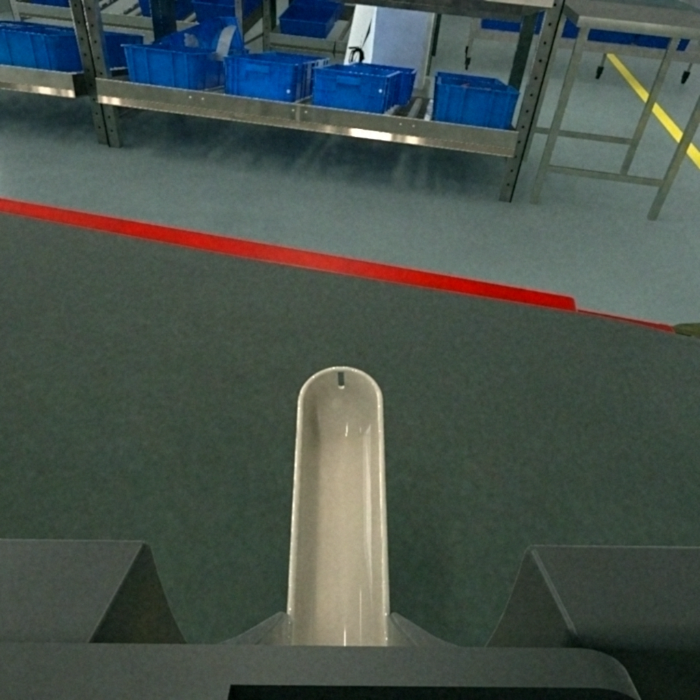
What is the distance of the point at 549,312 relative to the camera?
0.470 metres

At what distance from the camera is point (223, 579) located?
26.4cm

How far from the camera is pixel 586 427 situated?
36.4 centimetres

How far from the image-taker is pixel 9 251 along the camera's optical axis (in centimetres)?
48.2

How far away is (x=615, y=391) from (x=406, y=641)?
0.334m

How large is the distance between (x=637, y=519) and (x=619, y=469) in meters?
0.036

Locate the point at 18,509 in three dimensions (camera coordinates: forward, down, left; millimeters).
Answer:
(285, 82, 170)

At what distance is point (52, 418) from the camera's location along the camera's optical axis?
1.100 feet

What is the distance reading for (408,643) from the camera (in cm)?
11.1

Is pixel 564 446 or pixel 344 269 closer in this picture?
pixel 564 446

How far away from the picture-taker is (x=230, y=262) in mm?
495

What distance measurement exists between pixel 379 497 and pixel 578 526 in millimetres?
176

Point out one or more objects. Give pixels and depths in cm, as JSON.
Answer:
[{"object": "beige dustpan", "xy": [320, 546], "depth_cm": 17.8}]

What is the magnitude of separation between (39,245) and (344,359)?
0.999ft

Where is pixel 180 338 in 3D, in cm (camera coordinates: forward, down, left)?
(40.5, -0.8, 12.3)

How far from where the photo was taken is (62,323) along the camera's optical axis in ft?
1.338

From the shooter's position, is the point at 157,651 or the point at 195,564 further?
the point at 195,564

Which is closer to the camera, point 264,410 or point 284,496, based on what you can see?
point 284,496
